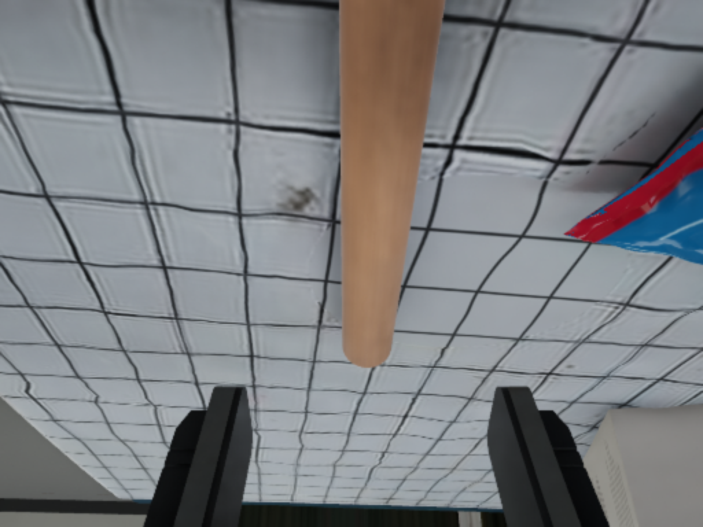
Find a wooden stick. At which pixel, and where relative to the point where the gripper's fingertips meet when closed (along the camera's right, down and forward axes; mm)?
(402,51), offset (8, -89, 4)

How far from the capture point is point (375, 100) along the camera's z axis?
15.3 cm

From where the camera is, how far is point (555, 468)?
11.1 cm

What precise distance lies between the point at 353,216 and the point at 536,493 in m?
0.114

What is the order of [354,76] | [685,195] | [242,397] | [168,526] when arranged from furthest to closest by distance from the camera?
1. [685,195]
2. [354,76]
3. [242,397]
4. [168,526]

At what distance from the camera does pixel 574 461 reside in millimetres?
117

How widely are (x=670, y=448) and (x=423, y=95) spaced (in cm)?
35.9

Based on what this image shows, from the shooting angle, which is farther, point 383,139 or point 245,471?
point 383,139

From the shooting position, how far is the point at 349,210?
0.648ft

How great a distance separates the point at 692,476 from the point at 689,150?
0.304 meters

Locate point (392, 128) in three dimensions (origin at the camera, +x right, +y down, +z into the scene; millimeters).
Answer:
(11, -38, 160)

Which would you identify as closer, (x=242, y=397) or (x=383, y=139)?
(x=242, y=397)

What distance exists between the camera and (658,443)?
0.398 meters

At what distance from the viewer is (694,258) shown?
0.199 meters

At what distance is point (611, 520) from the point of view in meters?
0.445

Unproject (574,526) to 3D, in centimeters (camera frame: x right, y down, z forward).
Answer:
(4.0, 4.7, 10.1)

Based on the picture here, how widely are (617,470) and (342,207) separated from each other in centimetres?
33.2

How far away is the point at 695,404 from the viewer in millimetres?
408
